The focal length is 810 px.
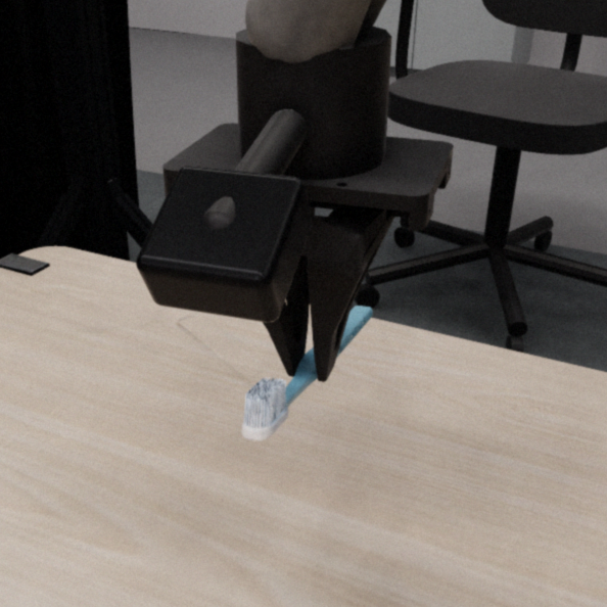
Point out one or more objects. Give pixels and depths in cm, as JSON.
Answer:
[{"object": "blue toothbrush", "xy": [259, 419], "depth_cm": 29.7}]

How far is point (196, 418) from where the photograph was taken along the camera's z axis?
0.461 meters

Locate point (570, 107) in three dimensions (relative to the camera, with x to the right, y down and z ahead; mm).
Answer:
(517, -378, 1604)

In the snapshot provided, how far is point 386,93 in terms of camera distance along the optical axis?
30.3cm

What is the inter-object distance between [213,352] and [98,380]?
0.075m

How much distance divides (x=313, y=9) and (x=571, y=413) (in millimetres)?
303

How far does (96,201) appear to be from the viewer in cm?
167.5

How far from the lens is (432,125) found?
1630 mm

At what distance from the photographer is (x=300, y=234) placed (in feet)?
0.817

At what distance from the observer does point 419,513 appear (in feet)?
1.300

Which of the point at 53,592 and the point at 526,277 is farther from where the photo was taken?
the point at 526,277

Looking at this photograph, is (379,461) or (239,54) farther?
(379,461)

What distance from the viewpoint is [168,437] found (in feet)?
1.461

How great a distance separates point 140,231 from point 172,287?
4.855 ft

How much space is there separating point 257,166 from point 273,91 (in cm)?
4.2

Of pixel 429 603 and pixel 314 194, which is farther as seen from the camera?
pixel 429 603

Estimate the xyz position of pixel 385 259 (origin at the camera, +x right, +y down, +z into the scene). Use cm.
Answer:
(21.3, -11.5, 211.7)

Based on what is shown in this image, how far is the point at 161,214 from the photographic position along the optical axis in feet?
0.800
